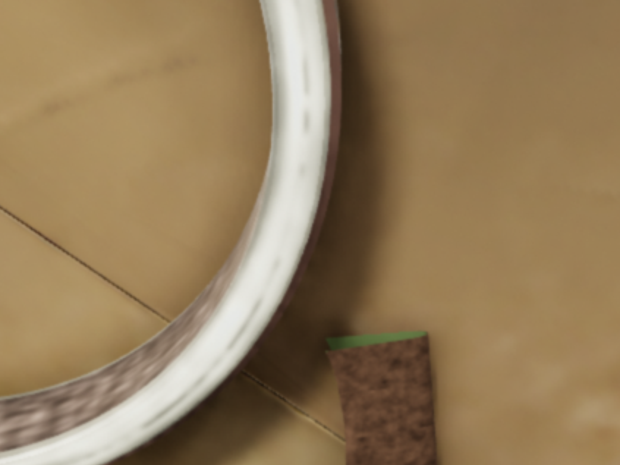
Looking at this photo, is the brown sandpaper strip at (x=389, y=464) or the large round ring at (x=289, y=203) farther from where the picture was taken? The brown sandpaper strip.
What's the range from the camera to the point at (x=208, y=387)? (Unit: cm) Round it. Don't use digits. Sixteen centimetres.
I'm trying to figure out how much farther back the point at (x=62, y=398) is than the point at (x=279, y=24). Any idea? (Unit: cm) Round it. Don't use digits. Five centimetres.
Tell me whether the point at (x=164, y=430) is closer to the camera than the point at (x=290, y=38). Answer yes or no. No.
the camera and the point at (x=356, y=426) less than 30 centimetres apart? Answer yes or no. Yes.
Quick one: depth of the point at (x=414, y=439)? (Unit: cm) Round it. Don't use digits. Nineteen centimetres.
Estimate the true distance between the large round ring at (x=289, y=203) and the point at (x=356, y=426). (Unit: cm) Round it. Don't use digits. Six centimetres.
